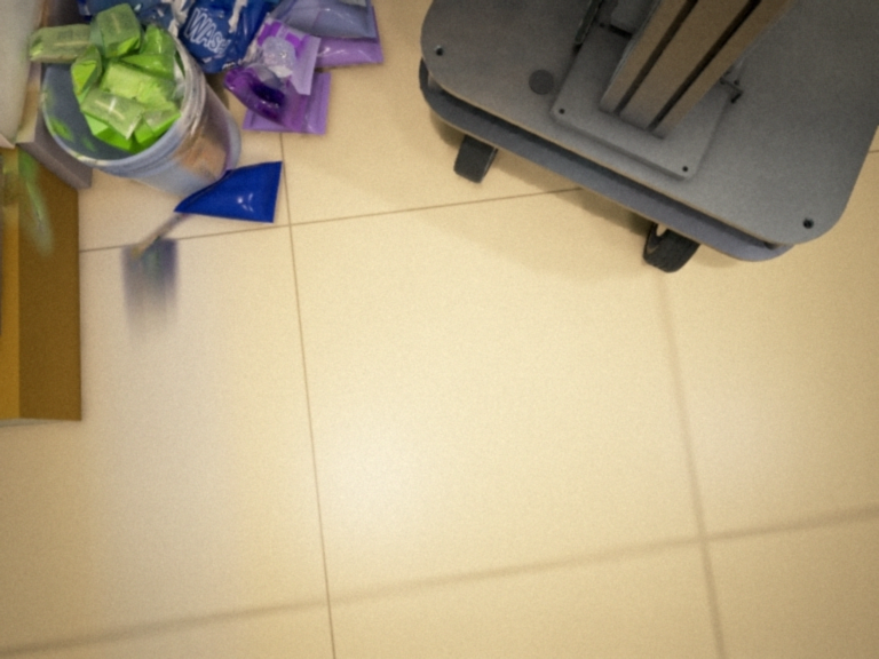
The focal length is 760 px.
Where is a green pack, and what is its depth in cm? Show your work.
Location: (70, 42)
Endpoints: (59, 26), (59, 62)
Apparent span = 62 - 26 = 36 px
Actual span ≈ 4.7 cm
Distance from the camera = focal length × actual span / apparent span = 760 × 4.7 / 36 = 99.2 cm
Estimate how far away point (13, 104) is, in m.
0.957
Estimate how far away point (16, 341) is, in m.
0.942
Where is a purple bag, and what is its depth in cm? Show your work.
Location: (298, 48)
Endpoints: (256, 43), (313, 67)
Apparent span = √((313 - 256)² + (67 - 43)²) = 62 px
Actual span ≈ 9.4 cm
Distance from the camera = focal length × actual span / apparent span = 760 × 9.4 / 62 = 115.2 cm
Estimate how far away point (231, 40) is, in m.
1.097
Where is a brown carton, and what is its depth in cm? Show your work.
Location: (49, 294)
Endpoints: (40, 163), (40, 424)
Apparent span = 424 - 163 = 261 px
Actual span ≈ 35.2 cm
Distance from the camera = focal length × actual span / apparent span = 760 × 35.2 / 261 = 102.5 cm
